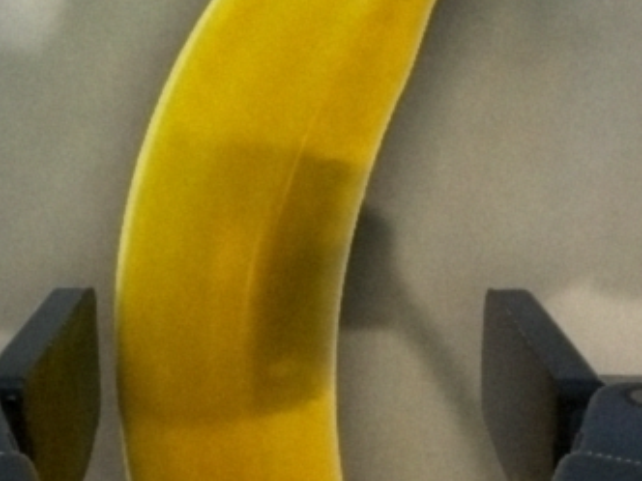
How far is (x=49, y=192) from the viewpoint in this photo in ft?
0.508

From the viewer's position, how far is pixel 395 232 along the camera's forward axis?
0.159 metres

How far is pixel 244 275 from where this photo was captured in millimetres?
122

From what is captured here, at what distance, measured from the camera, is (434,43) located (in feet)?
0.495

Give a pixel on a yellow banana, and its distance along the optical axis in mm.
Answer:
(258, 257), 122 mm

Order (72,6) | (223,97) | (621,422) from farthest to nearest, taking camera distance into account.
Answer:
1. (72,6)
2. (223,97)
3. (621,422)

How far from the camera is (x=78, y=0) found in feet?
0.481

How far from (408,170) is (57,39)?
6.5cm

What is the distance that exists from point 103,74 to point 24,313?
4.6 centimetres

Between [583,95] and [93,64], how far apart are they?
0.084 metres

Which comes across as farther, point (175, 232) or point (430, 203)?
point (430, 203)

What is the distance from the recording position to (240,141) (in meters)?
0.119

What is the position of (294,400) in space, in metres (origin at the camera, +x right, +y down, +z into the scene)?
(-0.004, 0.024, 0.133)

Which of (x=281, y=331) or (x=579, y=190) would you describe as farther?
(x=579, y=190)

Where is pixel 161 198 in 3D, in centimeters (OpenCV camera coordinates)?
(-2.2, -0.6, 12.1)

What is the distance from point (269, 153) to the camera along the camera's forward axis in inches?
4.70

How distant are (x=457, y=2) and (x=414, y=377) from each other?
0.223ft

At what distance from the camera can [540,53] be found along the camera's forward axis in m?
0.152
